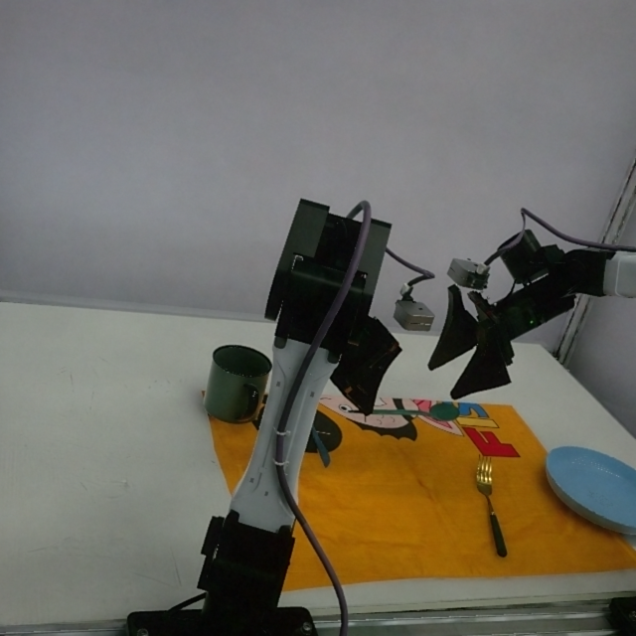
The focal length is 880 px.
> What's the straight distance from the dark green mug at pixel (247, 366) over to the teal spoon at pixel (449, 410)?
Approximately 1.0 ft.
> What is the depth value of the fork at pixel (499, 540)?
Maybe 3.9 ft.
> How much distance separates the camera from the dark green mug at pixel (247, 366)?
It's 4.4 ft away.
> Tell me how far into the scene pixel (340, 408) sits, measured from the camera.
4.7 ft, roughly.
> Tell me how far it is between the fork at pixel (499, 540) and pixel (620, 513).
The distance is about 0.9 ft.
